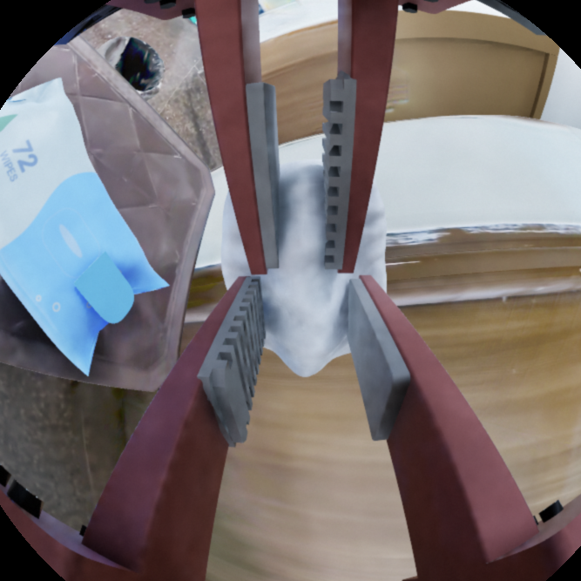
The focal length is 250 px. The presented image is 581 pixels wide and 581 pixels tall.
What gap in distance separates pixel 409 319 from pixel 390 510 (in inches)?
12.46

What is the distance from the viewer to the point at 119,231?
0.149 metres

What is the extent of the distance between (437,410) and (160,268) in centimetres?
27.0

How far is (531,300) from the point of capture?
0.864ft

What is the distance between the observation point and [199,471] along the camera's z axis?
1.06 inches

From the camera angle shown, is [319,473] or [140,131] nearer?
[140,131]

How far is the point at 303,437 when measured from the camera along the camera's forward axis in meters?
0.361

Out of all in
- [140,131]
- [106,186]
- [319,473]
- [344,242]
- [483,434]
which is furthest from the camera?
[319,473]

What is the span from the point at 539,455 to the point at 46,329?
1.950 ft

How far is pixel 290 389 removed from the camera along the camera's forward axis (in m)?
0.393

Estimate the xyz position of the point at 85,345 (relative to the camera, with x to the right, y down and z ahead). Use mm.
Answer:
(-139, 34, 127)

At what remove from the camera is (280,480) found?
0.352m

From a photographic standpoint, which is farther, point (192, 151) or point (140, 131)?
point (192, 151)

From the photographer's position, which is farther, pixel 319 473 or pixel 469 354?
pixel 319 473

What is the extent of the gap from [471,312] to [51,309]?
18.14 inches

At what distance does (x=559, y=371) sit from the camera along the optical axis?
211 mm

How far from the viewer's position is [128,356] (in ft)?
0.629

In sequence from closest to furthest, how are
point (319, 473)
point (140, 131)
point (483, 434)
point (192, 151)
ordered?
point (483, 434)
point (140, 131)
point (192, 151)
point (319, 473)

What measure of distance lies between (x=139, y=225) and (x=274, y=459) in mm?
410

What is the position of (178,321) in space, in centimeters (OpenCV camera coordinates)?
(-12.3, 3.3, 25.4)

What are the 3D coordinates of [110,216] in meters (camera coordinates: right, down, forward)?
(-0.127, -0.054, 0.140)

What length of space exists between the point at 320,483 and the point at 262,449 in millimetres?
119

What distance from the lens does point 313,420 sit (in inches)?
14.31
